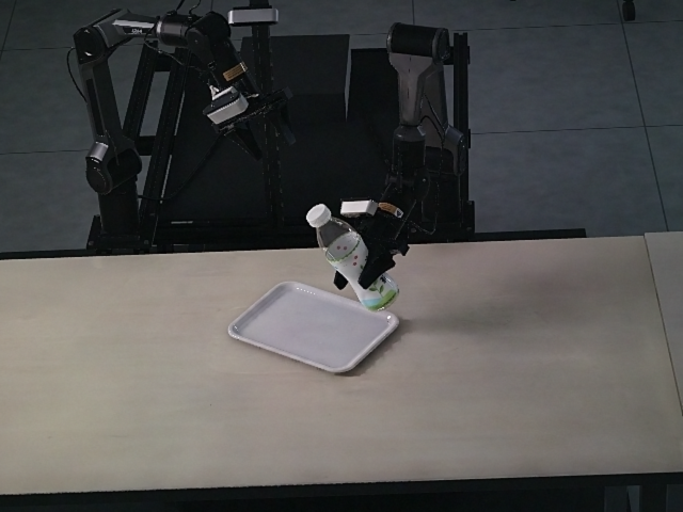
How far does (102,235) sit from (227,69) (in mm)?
527

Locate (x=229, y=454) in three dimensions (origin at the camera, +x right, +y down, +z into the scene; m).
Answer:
(-0.183, 0.326, 3.705)

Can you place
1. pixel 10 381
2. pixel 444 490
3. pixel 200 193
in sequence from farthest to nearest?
pixel 200 193, pixel 10 381, pixel 444 490

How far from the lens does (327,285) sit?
161.83 inches

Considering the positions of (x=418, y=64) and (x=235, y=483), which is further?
(x=418, y=64)

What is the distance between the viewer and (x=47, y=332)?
4.030 m

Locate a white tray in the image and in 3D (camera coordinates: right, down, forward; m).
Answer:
(342, 338), at (0.001, 0.145, 3.960)

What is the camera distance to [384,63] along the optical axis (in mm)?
4839

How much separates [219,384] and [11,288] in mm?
514

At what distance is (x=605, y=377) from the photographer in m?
3.832

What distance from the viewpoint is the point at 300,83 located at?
4.637 metres

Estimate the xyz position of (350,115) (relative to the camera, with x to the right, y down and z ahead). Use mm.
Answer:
(19, -289, 4656)

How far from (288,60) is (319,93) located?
0.532 ft

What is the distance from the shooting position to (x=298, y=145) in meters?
4.564

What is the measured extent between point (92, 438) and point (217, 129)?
23.08 inches

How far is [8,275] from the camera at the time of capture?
419.1cm

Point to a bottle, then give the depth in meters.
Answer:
(329,234), 3.853 meters

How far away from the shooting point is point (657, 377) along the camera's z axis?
12.549 ft
